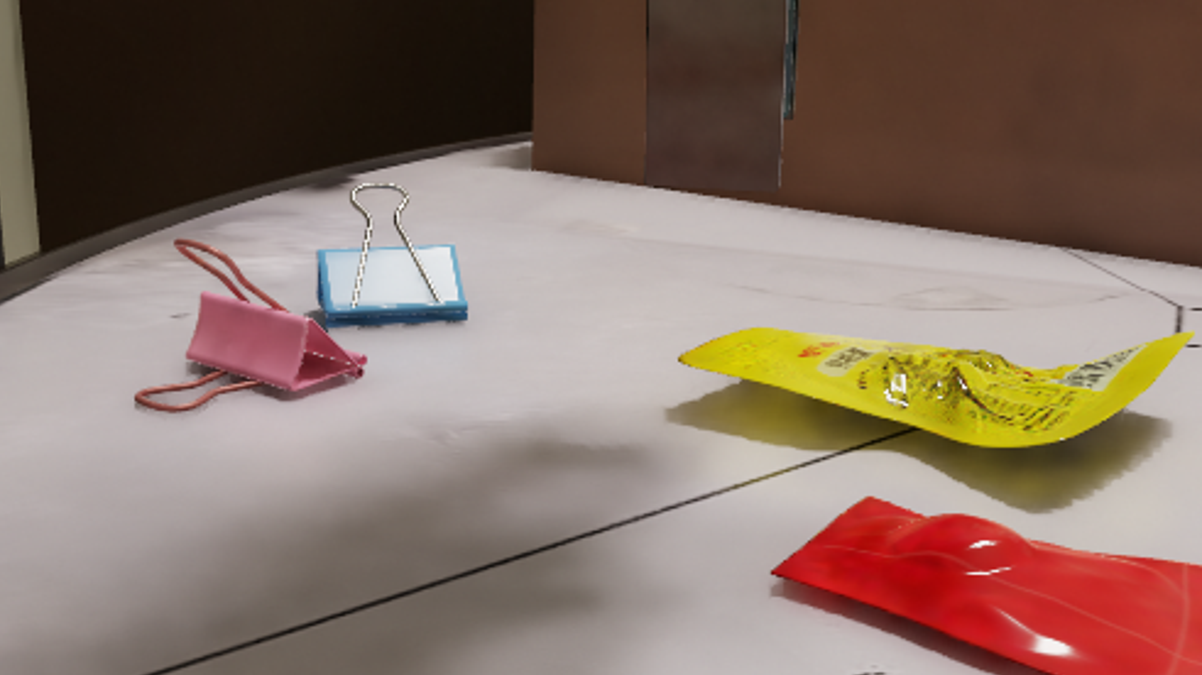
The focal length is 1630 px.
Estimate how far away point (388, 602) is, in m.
0.298
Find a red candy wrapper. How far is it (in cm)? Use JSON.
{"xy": [933, 585], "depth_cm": 29.6}
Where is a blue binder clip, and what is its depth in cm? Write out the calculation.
Location: (356, 297)
Edges: (316, 258), (454, 250)
Apparent size = √((454 - 316)² + (258 - 250)²) = 138 px
Real size ≈ 4.0 cm
Distance from the camera = focal length · real size / apparent size = 1630 · 4.0 / 138 = 47.2 cm
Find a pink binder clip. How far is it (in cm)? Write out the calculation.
Location: (260, 358)
Edges: (194, 330), (364, 373)
Apparent size = √((364 - 194)² + (373 - 330)²) = 175 px
Real size ≈ 4.5 cm
Distance from the camera = focal length · real size / apparent size = 1630 · 4.5 / 175 = 41.9 cm
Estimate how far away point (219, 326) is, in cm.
41.9
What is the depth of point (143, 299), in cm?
48.6
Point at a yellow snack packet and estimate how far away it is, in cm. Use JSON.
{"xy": [853, 372], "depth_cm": 39.8}
